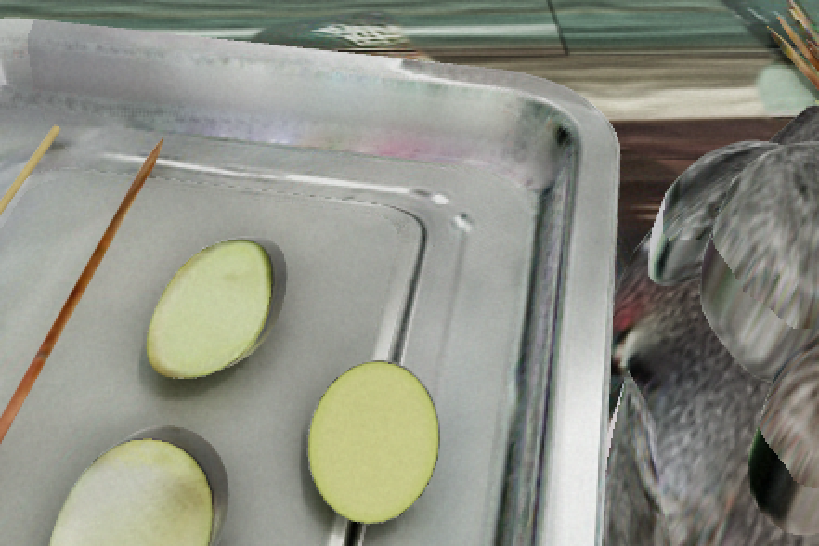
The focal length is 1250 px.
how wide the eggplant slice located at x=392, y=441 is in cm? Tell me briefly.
Probably around 2.7 centimetres.
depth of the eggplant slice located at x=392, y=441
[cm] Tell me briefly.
Somewhere near 26.1 centimetres.
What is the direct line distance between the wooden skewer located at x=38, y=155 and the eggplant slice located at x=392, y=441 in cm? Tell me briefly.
Close to 14.5 centimetres.
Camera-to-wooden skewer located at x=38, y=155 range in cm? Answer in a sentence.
The camera is 34.0 centimetres from the wooden skewer located at x=38, y=155.
